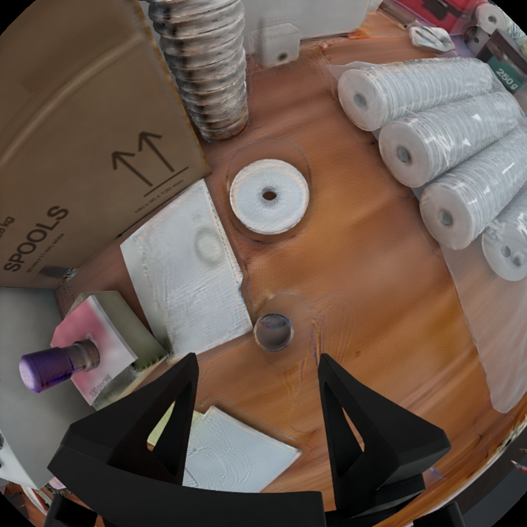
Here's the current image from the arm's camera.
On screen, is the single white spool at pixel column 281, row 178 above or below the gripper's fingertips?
The single white spool at pixel column 281, row 178 appears above the gripper's fingertips in the photo.

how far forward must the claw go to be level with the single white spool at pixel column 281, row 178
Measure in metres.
0.089 m in the pointing direction.

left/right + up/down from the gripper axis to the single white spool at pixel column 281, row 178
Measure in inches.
To line the gripper up with the single white spool at pixel column 281, row 178 in its own frame, it should move 0.6 in right and 3.3 in up.

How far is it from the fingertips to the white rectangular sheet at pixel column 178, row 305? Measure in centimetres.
Around 8.3 cm to the white rectangular sheet at pixel column 178, row 305.

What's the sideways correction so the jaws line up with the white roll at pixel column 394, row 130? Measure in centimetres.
From here, 9.9 cm right.

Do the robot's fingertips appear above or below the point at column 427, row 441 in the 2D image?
In the 2D image, the robot's fingertips are above the point at column 427, row 441.

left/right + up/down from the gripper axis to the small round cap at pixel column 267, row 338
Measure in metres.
The sideways and vertical offset from the gripper's axis to the small round cap at pixel column 267, row 338 is 0.006 m right and 0.021 m down.

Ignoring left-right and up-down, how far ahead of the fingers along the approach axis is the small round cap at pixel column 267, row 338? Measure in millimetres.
44 mm ahead.

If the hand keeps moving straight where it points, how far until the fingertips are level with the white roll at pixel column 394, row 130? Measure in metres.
About 0.080 m along the axis.

